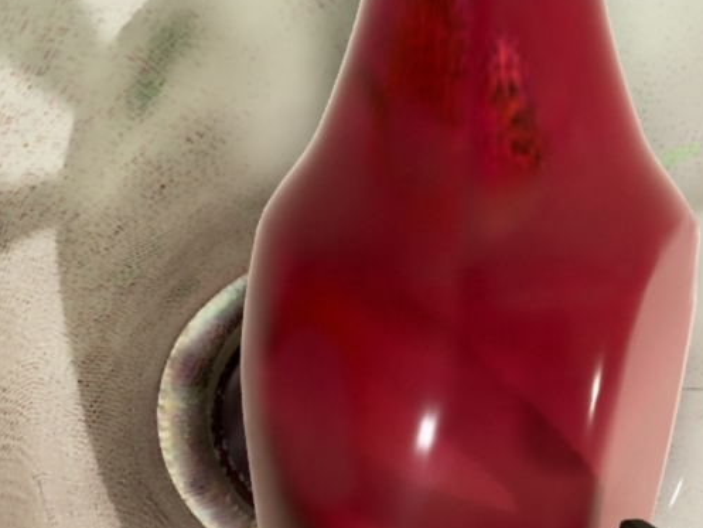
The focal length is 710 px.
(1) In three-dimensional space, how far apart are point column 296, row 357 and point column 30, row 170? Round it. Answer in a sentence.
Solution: From point column 296, row 357 to point column 30, row 170 it is 6 centimetres.
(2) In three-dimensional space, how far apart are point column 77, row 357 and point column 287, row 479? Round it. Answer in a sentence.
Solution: From point column 77, row 357 to point column 287, row 479 it is 7 centimetres.
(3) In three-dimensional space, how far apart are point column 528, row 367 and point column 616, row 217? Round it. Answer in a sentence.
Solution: From point column 528, row 367 to point column 616, row 217 it is 2 centimetres.
